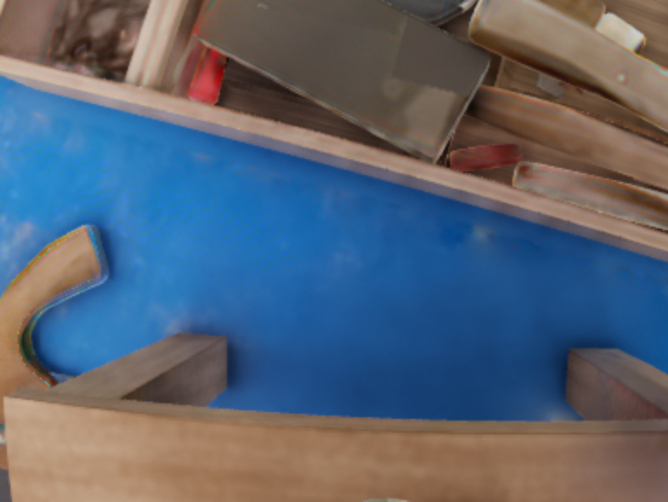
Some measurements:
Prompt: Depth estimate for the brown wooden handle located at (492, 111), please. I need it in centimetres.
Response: Approximately 35.7 cm.

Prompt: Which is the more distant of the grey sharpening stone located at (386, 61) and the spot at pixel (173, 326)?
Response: The spot at pixel (173, 326).

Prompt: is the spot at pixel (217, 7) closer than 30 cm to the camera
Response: no

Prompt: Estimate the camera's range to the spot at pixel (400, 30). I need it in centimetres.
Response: It's roughly 33.9 cm from the lens.

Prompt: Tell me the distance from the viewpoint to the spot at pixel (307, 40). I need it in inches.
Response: 13.7 in.

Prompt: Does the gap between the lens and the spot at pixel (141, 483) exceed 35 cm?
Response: no

